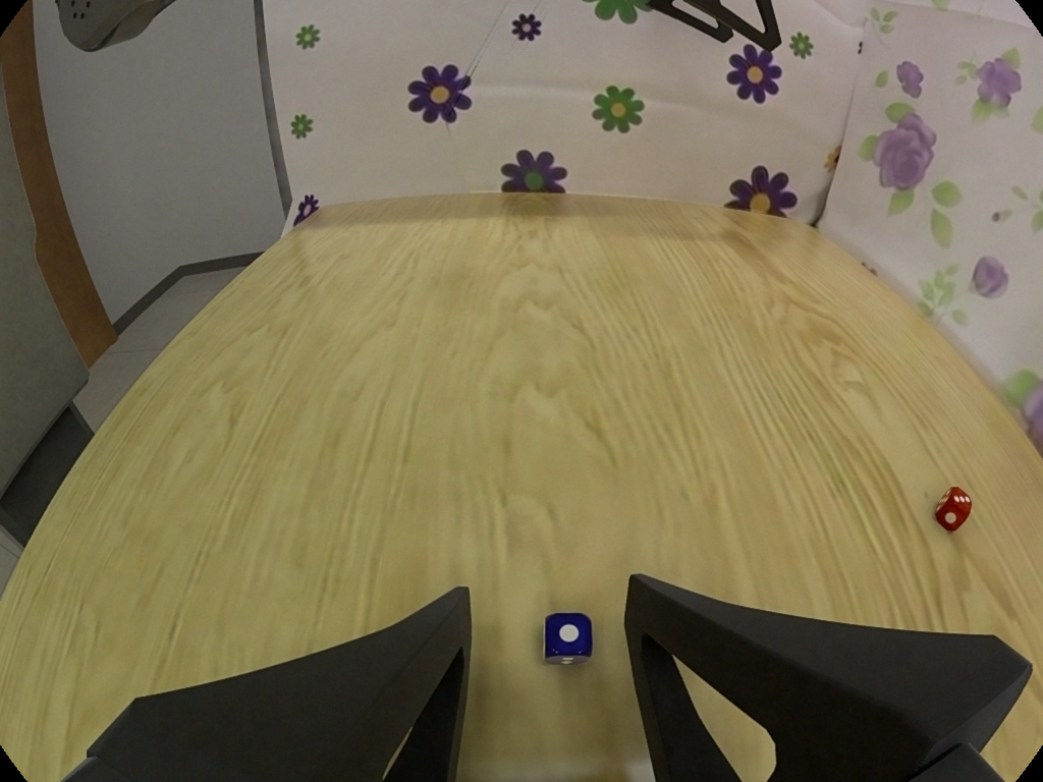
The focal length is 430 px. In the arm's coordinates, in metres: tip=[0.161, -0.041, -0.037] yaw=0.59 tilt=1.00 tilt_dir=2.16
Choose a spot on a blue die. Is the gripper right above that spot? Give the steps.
Blue die: at (558, 633)
Spot straight below the gripper: (545, 627)
Gap right in the image ≈ 0.003 m
Gap up in the image ≈ -0.002 m
Image right, in the arm's axes = (cos(yaw), sin(yaw)) = (cos(0.59), sin(0.59)) = (0.831, 0.556)
Image up, in the arm's axes = (-sin(yaw), cos(yaw)) = (-0.556, 0.831)
Move = gap right × image right + gap up × image up = 0.003 × (0.831, 0.556) + (-0.002) × (-0.556, 0.831) = (0.004, 0.000) m
New position = tip + move = (0.161, -0.041) + (0.004, 0.000) = (0.165, -0.041) m
Length of the move = √(0.004² + 0.000²) = 0.004 m
Lined up (within 0.02 m)? 0.004 < 0.02, so yes
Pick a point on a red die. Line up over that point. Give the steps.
Red die: at (953, 513)
Spot straight below the gripper: (545, 627)
Gap right in the image ≈ 0.176 m
Gap up in the image ≈ 0.015 m
Image right, in the arm's axes = (cos(yaw), sin(yaw)) = (cos(0.59), sin(0.59)) = (0.831, 0.556)
Image up, in the arm's axes = (-sin(yaw), cos(yaw)) = (-0.556, 0.831)
Move = gap right × image right + gap up × image up = 0.176 × (0.831, 0.556) + 0.015 × (-0.556, 0.831) = (0.138, 0.110) m
New position = tip + move = (0.161, -0.041) + (0.138, 0.110) = (0.299, 0.069) m
Length of the move = √(0.138² + 0.110²) = 0.176 m
Already lined up (within 0.02 m)? 0.176 ≥ 0.02, so no
